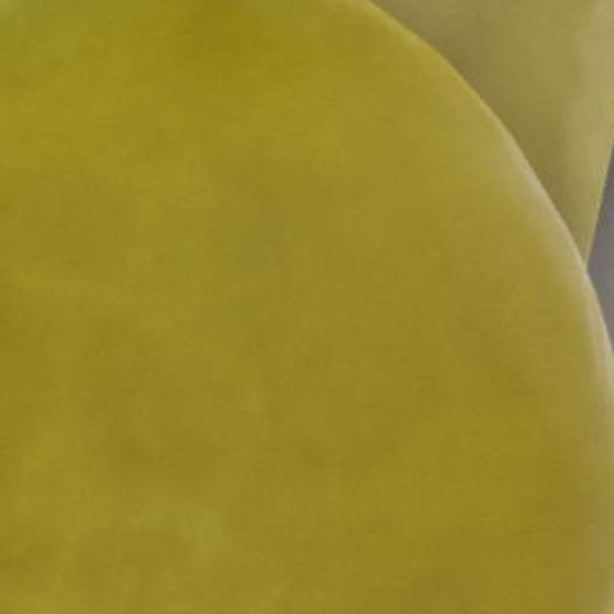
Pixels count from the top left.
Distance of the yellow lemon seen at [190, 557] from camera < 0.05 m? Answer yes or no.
no
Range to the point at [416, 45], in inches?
3.2
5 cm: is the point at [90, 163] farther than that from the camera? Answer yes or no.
yes
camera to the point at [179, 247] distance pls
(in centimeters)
6.6
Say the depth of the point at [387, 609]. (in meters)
0.068
